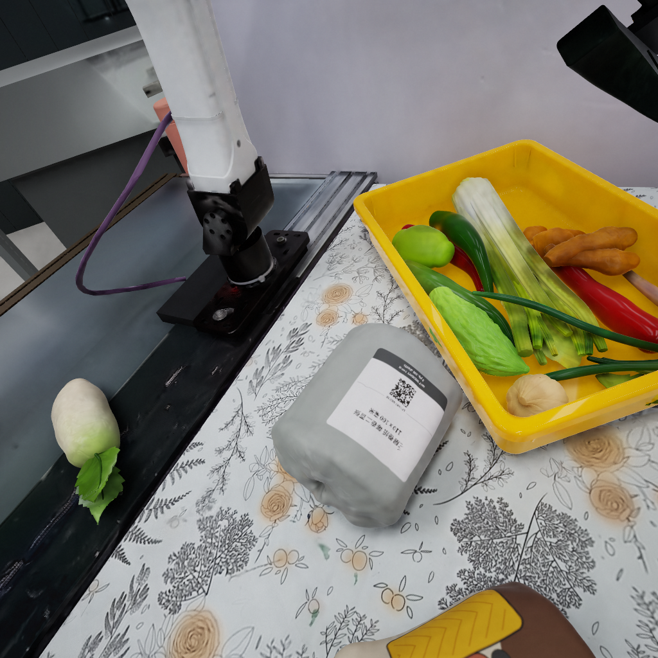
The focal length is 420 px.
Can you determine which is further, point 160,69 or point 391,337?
point 160,69

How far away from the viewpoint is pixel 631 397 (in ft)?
0.92

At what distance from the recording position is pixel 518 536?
11.56 inches

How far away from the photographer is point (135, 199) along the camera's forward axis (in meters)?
0.90

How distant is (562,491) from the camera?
0.31 metres

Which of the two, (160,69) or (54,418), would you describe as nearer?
(160,69)

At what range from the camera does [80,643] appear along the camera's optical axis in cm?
31.0

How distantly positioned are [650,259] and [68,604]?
60.8cm

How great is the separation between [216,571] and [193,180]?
358 millimetres

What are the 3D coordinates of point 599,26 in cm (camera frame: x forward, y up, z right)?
(17.6, 12.8, 11.4)

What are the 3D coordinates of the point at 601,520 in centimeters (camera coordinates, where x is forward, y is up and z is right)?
(28.9, -13.2, 18.8)

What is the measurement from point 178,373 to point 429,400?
1.027 ft

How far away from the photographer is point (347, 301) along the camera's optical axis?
1.650 feet

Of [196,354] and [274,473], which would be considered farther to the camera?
[196,354]

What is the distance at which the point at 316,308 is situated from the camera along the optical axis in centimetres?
50.7

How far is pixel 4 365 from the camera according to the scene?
1.900 ft

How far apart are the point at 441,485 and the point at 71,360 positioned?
0.49 m
